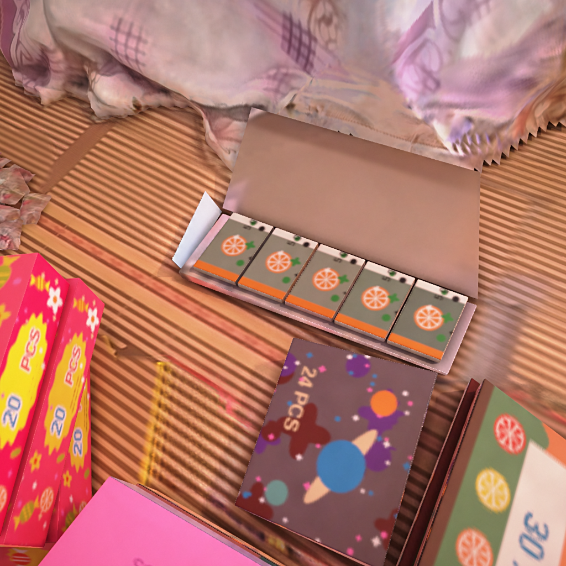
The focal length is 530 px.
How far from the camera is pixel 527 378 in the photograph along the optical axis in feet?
1.479

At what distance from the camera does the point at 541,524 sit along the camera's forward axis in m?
0.343

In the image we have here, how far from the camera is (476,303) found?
1.615 ft

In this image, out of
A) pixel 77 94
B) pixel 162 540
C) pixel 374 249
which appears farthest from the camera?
pixel 77 94

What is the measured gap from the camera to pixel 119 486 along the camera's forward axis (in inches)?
13.77

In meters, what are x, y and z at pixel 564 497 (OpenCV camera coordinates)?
(0.187, 0.143, 0.349)

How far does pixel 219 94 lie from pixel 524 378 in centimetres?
43.2

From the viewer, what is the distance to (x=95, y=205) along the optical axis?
1.988 ft

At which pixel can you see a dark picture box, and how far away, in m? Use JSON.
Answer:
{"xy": [368, 426], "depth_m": 0.405}

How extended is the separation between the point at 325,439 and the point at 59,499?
8.04 inches

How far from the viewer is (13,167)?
63.7cm

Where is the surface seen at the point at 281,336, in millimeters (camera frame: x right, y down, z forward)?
(-2, 52, 502)

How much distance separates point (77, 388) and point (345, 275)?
0.256m

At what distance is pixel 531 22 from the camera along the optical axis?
0.514 m

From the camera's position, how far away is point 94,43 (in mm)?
620

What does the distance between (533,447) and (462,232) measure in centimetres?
20.3

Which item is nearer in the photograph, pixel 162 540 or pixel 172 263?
pixel 162 540

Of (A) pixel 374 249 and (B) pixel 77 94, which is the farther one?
(B) pixel 77 94

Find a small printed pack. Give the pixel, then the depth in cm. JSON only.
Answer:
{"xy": [375, 301], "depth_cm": 48.6}
